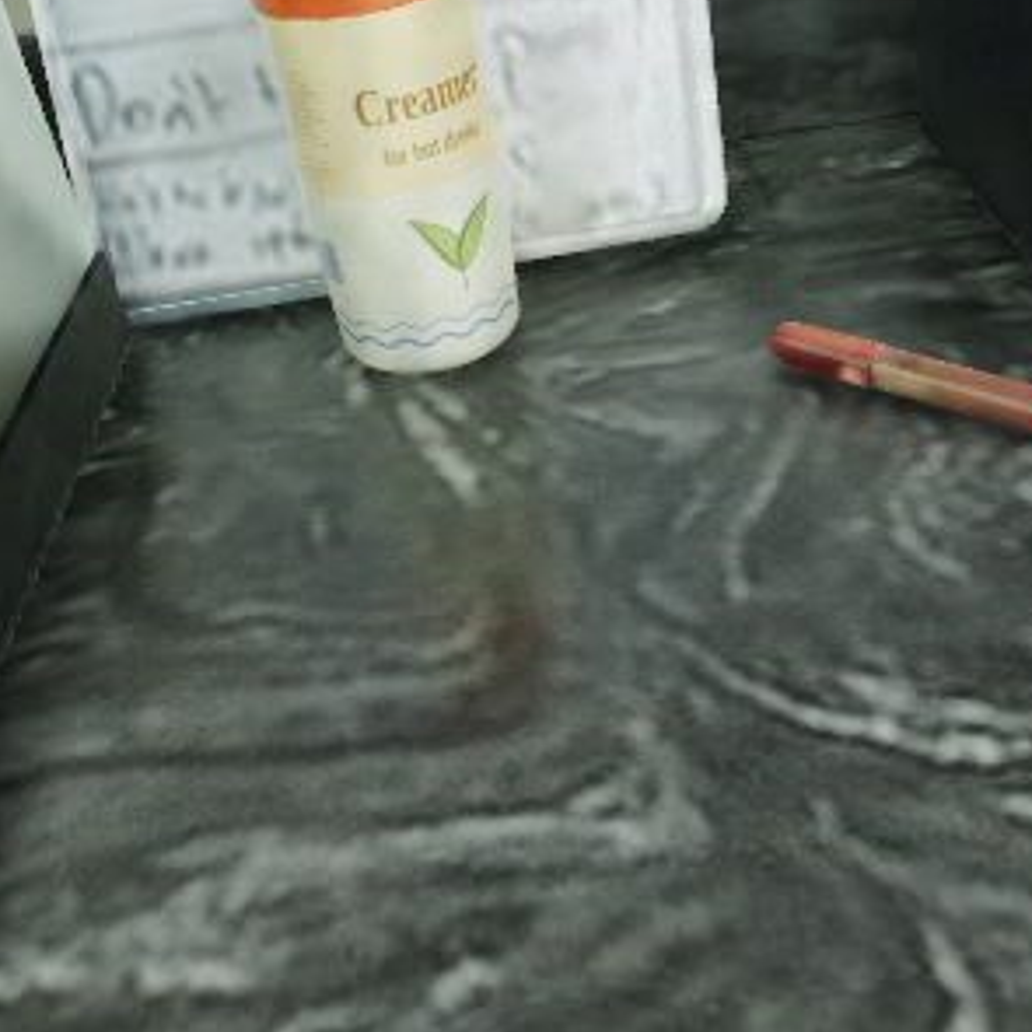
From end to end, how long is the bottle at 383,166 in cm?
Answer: Approximately 13.2 cm
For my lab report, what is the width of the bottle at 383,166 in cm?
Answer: Approximately 7.4 cm
